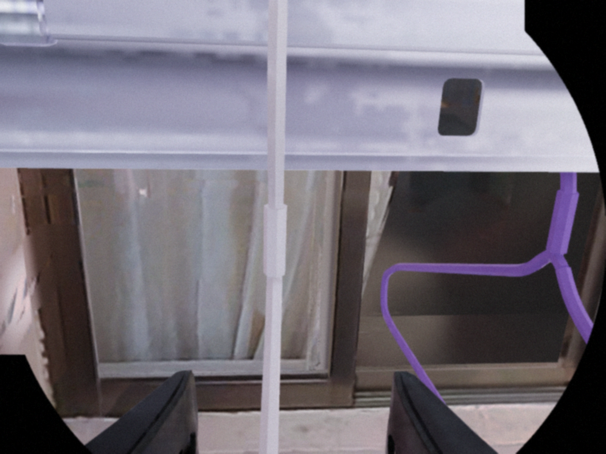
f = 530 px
3D distance between the purple plastic hanger seen at (559,214) and the white plastic hanger seen at (275,63) ... 13cm.
range to pixel (413,377) ... 10cm.
nearest pick (pixel (215,30), the purple plastic hanger seen at (559,214)) ... Pixel (215,30).
true distance pixel (215,30) to pixel (402,106) ... 7cm.
camera-to-pixel (402,106) distance ... 18cm.
